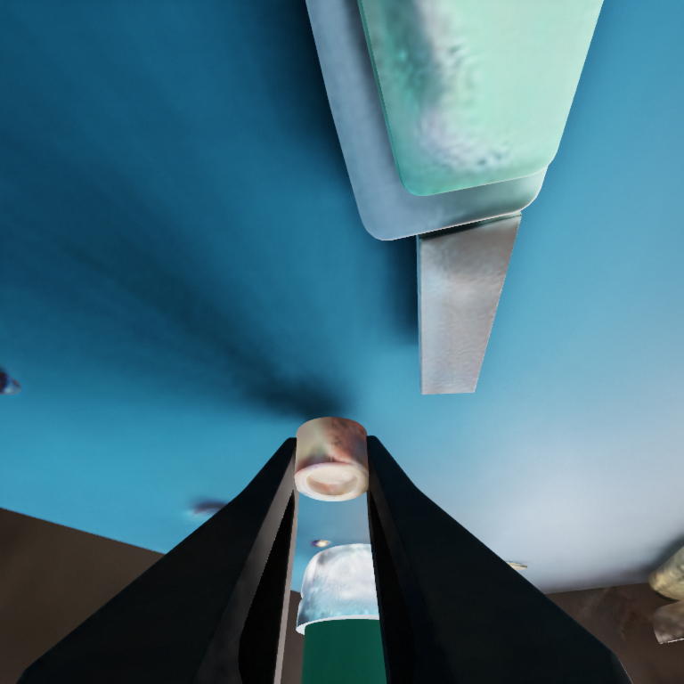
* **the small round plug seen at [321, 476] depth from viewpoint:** 4 inches
